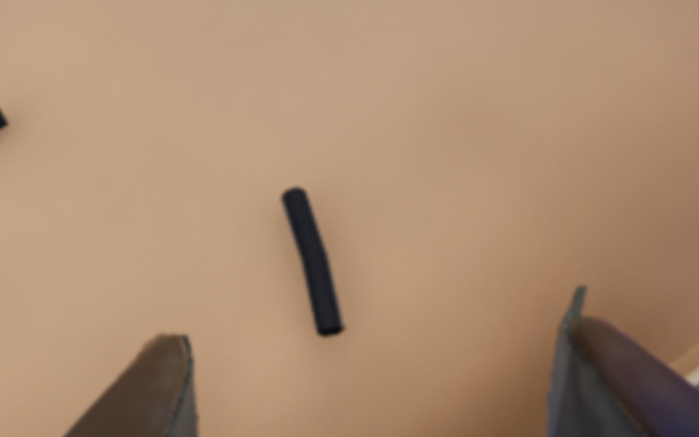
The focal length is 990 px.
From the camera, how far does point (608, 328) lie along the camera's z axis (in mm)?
83

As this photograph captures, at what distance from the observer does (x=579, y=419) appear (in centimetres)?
7.9

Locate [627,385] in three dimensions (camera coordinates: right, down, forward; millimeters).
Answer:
(20, 12, 72)

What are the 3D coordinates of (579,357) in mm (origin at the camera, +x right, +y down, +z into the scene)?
(19, 11, 80)

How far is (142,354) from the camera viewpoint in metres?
0.082

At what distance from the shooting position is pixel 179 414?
0.072 metres

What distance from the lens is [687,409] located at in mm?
68

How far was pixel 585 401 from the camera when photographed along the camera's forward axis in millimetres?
78

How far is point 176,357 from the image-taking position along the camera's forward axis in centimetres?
8.1

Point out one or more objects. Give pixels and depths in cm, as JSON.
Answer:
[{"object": "black sleeve", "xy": [307, 249], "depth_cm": 11.4}]

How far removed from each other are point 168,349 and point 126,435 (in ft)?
0.054

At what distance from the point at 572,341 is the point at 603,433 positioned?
0.036 feet

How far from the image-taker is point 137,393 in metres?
0.073
